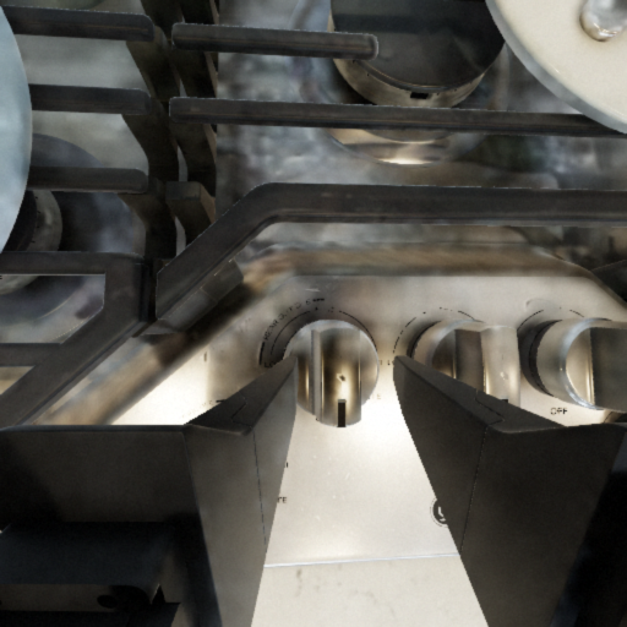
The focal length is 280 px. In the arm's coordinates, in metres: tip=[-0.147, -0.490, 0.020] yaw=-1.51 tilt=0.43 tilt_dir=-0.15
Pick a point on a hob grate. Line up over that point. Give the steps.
Hob grate: pixel (398, 203)
Spot straight below the gripper: (340, 366)
Error right in the image: about 0.024 m
Error up in the image: about 0.069 m
Image right, in the arm's axes = (cos(yaw), sin(yaw)) = (cos(-1.51), sin(-1.51)) = (0.061, -0.998)
Image up, in the arm's axes = (-sin(yaw), cos(yaw)) = (0.998, 0.061)
Move = error right * image right + error up * image up = 0.024 * (0.061, -0.998) + 0.069 * (0.998, 0.061) = (0.070, -0.020) m
Target = tip + move = (-0.147, -0.490) + (0.070, -0.020) = (-0.077, -0.510) m
Distance to move = sqrt(0.070^2 + (-0.020)^2) = 0.073 m
Lined up before the move (within 0.02 m)? 0.073 >= 0.02, so no
